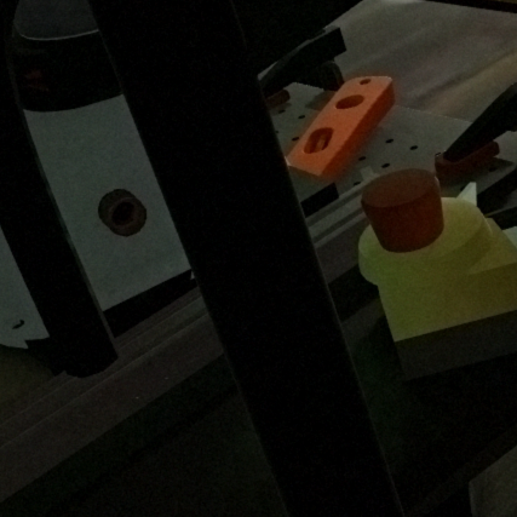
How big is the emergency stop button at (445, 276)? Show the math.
Real size ≈ 10.4 cm
Endpoints: (417, 168), (469, 364)
Apparent size = sqrt((469 - 417)^2 + (364 - 168)^2) = 203 px
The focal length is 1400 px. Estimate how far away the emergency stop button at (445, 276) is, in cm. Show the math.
Depth = focal length * real size / apparent size = 1400 * 10.4 / 203 = 71.7 cm
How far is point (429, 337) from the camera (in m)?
0.714
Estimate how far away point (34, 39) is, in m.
0.784
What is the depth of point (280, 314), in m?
0.376
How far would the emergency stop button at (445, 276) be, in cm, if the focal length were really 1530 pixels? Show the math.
Depth = focal length * real size / apparent size = 1530 * 10.4 / 203 = 78.4 cm
